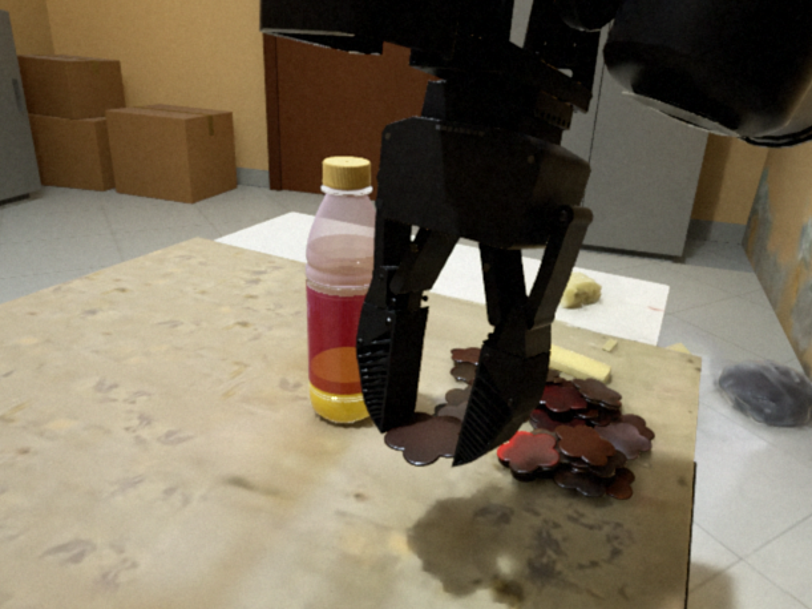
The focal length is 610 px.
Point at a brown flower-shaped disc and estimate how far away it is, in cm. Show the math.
Location: (584, 446)
Edges: (555, 432), (615, 455)
Size in the image = sqrt((615 - 555)^2 + (455 - 432)^2) = 64 px
Physical size ≈ 4.0 cm
Depth = focal length * physical size / size in the image = 610 * 4.0 / 64 = 38.1 cm
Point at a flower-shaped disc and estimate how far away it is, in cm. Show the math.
Location: (520, 452)
Edges: (497, 452), (556, 452)
Size in the image = 556 - 497 = 59 px
Physical size ≈ 3.9 cm
Depth = focal length * physical size / size in the image = 610 * 3.9 / 59 = 40.3 cm
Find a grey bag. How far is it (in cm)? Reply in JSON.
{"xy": [795, 398], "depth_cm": 150.8}
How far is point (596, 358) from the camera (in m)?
0.550
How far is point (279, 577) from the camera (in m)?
0.309
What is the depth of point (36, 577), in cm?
30.0
